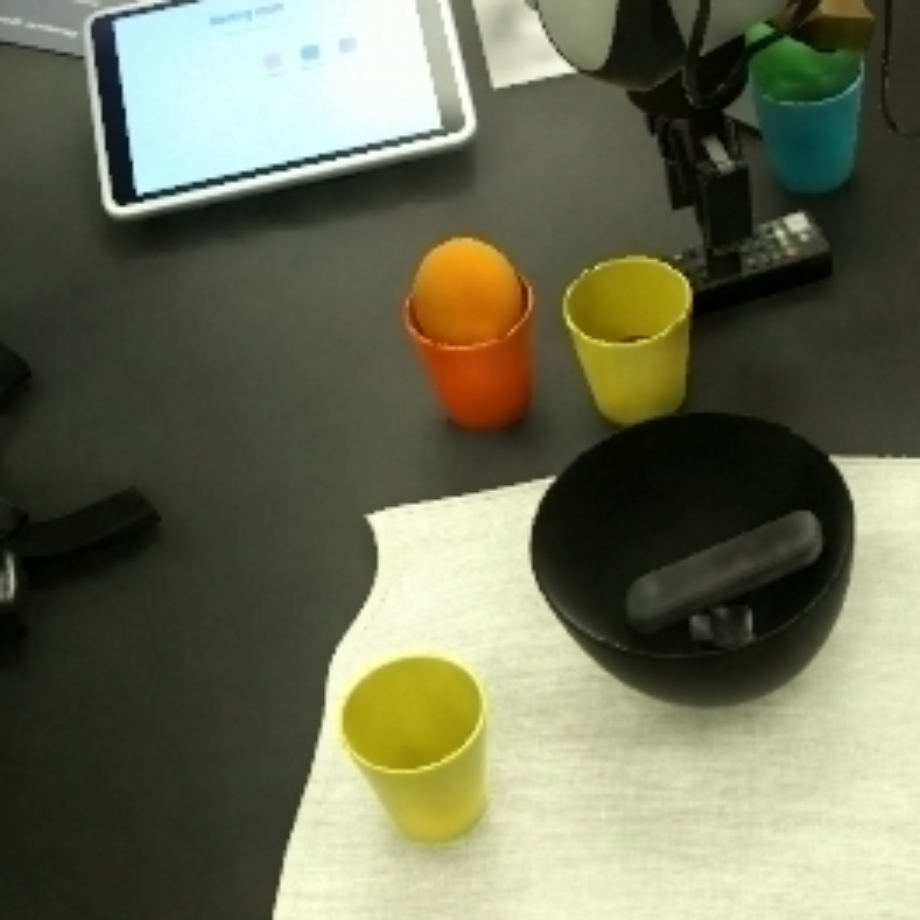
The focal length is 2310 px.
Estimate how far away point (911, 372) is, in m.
1.44
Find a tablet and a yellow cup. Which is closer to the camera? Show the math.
Tablet: pixel (271, 92), depth ~ 162.9 cm
Yellow cup: pixel (393, 704), depth ~ 123.4 cm
Compare the depths: 123.4 < 162.9
Closer: yellow cup
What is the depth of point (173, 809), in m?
1.27
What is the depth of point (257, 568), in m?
1.39
